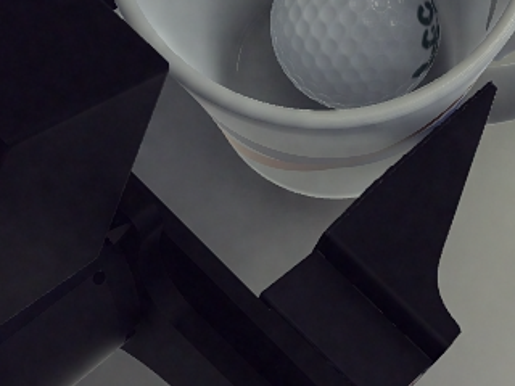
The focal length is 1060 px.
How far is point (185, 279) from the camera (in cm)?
18.9
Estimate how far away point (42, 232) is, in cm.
14.6
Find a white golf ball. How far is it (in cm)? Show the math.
Position in the image: (361, 50)
Edge pixels: (272, 43), (437, 1)
Size in pixels = √((437 − 272)² + (43 − 1)²) = 170 px
Physical size ≈ 4.2 cm
Distance = focal length × physical size / size in pixels = 1060 × 4.2 / 170 = 26.2 cm
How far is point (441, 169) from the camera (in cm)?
21.6
